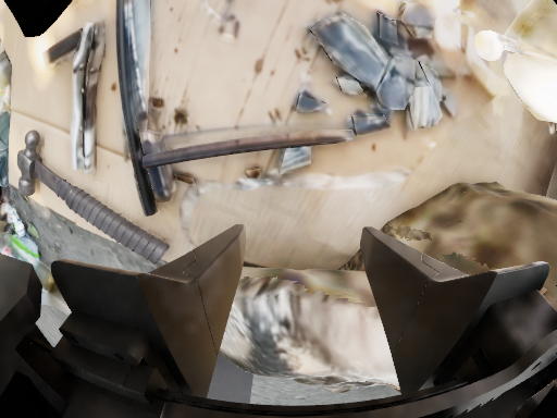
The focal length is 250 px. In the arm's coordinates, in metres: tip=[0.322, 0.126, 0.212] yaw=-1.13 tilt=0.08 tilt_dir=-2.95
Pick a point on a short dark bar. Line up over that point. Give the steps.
Short dark bar: at (70, 46)
Where the gripper would land: (297, 146)
Offset right in the image ≈ -0.288 m
Offset up in the image ≈ 0.157 m
Image right, in the arm's axes = (cos(yaw), sin(yaw)) = (cos(-1.13), sin(-1.13)) = (0.427, -0.904)
Image up, in the arm's axes = (-sin(yaw), cos(yaw)) = (0.904, 0.427)
Move = offset right · image right + offset up · image up = -0.288 · (0.427, -0.904) + 0.157 · (0.904, 0.427) = (0.019, 0.327) m
Target = tip + move = (0.322, 0.126) + (0.019, 0.327) = (0.341, 0.453) m
Length of the move = √(0.019² + 0.327²) = 0.328 m
Lined up already (within 0.02 m)? 0.328 ≥ 0.02, so no
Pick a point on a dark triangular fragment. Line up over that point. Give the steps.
Dark triangular fragment: at (308, 105)
Where the gripper would land: (297, 146)
Offset right in the image ≈ 0.009 m
Offset up in the image ≈ 0.045 m
Image right, in the arm's axes = (cos(yaw), sin(yaw)) = (cos(-1.13), sin(-1.13)) = (0.427, -0.904)
Image up, in the arm's axes = (-sin(yaw), cos(yaw)) = (0.904, 0.427)
Move = offset right · image right + offset up · image up = 0.009 · (0.427, -0.904) + 0.045 · (0.904, 0.427) = (0.045, 0.011) m
Target = tip + move = (0.322, 0.126) + (0.045, 0.011) = (0.367, 0.137) m
Length of the move = √(0.045² + 0.011²) = 0.046 m
Lined up already (within 0.02 m)? 0.046 ≥ 0.02, so no
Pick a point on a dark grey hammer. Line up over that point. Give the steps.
Dark grey hammer: at (127, 238)
Where the gripper would land: (297, 146)
Offset right in the image ≈ -0.219 m
Offset up in the image ≈ -0.108 m
Image right, in the arm's axes = (cos(yaw), sin(yaw)) = (cos(-1.13), sin(-1.13)) = (0.427, -0.904)
Image up, in the arm's axes = (-sin(yaw), cos(yaw)) = (0.904, 0.427)
Move = offset right · image right + offset up · image up = -0.219 · (0.427, -0.904) + (-0.108) · (0.904, 0.427) = (-0.191, 0.152) m
Target = tip + move = (0.322, 0.126) + (-0.191, 0.152) = (0.131, 0.278) m
Length of the move = √((-0.191)² + 0.152²) = 0.244 m
Lined up already (within 0.02 m)? 0.244 ≥ 0.02, so no
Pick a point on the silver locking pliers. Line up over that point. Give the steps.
Silver locking pliers: at (91, 40)
Where the gripper would land: (297, 146)
Offset right in the image ≈ -0.237 m
Offset up in the image ≈ 0.148 m
Image right, in the arm's axes = (cos(yaw), sin(yaw)) = (cos(-1.13), sin(-1.13)) = (0.427, -0.904)
Image up, in the arm's axes = (-sin(yaw), cos(yaw)) = (0.904, 0.427)
Move = offset right · image right + offset up · image up = -0.237 · (0.427, -0.904) + 0.148 · (0.904, 0.427) = (0.033, 0.277) m
Target = tip + move = (0.322, 0.126) + (0.033, 0.277) = (0.355, 0.403) m
Length of the move = √(0.033² + 0.277²) = 0.279 m
Lined up already (within 0.02 m)? 0.279 ≥ 0.02, so no
